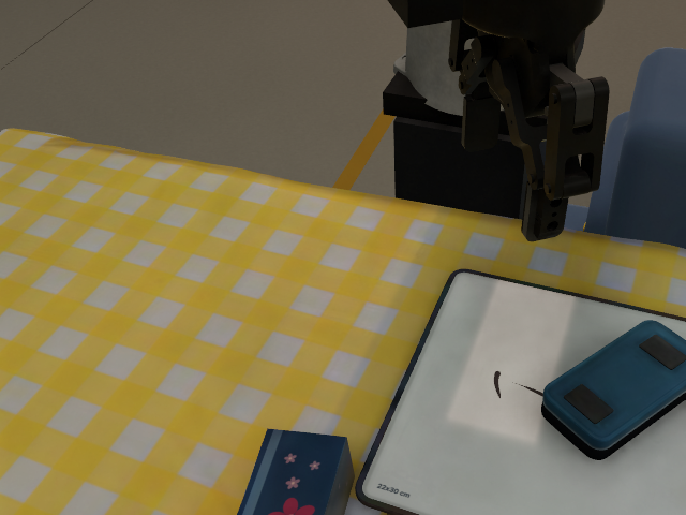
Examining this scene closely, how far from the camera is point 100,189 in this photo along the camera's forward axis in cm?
79.3

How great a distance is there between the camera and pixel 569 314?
2.053ft

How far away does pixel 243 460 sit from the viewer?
55.1 centimetres

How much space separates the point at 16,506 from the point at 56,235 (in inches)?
11.08

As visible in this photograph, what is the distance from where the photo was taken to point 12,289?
69.3 cm

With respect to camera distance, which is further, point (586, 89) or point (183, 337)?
point (183, 337)

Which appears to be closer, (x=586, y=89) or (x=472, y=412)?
(x=586, y=89)

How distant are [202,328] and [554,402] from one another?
27.5cm

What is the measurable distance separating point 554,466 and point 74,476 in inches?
12.48

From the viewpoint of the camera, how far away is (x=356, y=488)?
1.717ft

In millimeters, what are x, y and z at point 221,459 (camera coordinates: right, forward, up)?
(-82, 553, -136)

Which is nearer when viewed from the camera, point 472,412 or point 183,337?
point 472,412

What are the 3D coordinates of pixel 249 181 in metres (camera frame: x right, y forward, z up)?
(-0.090, 0.788, 0.073)

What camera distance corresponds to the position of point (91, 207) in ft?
2.533

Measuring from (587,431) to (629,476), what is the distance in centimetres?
3.9

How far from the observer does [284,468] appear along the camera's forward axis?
50.0cm

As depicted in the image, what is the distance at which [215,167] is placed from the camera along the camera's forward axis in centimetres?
80.9
